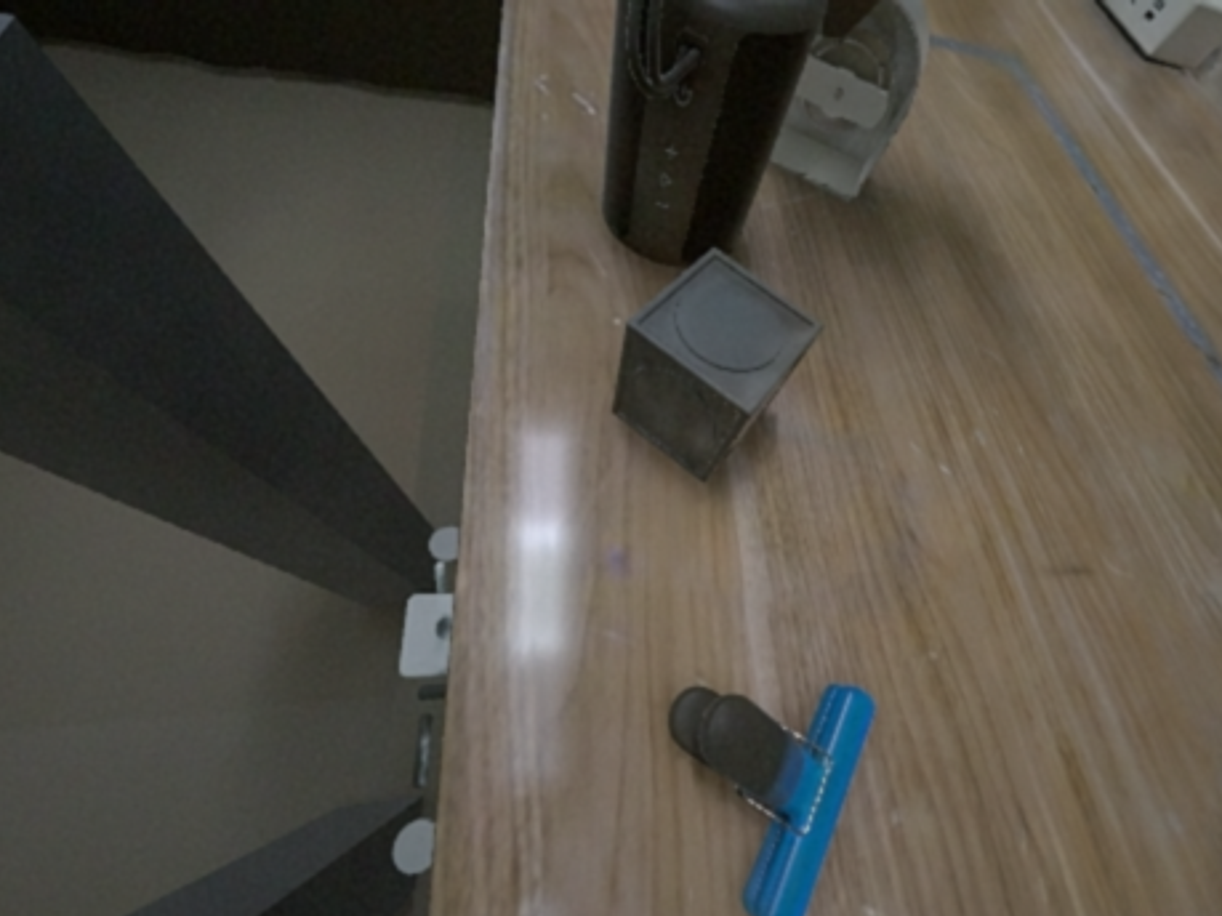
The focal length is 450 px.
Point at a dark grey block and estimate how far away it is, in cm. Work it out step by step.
Position in the image: (672, 390)
Endpoints: (642, 436), (761, 282)
Apparent span = sqrt((761 - 642)^2 + (436 - 282)^2) = 195 px
True span: about 7.6 cm
Distance from the camera = focal length * true span / apparent span = 450 * 7.6 / 195 = 17.5 cm
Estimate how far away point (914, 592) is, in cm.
19.5
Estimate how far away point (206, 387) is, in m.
0.34
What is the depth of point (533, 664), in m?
0.16
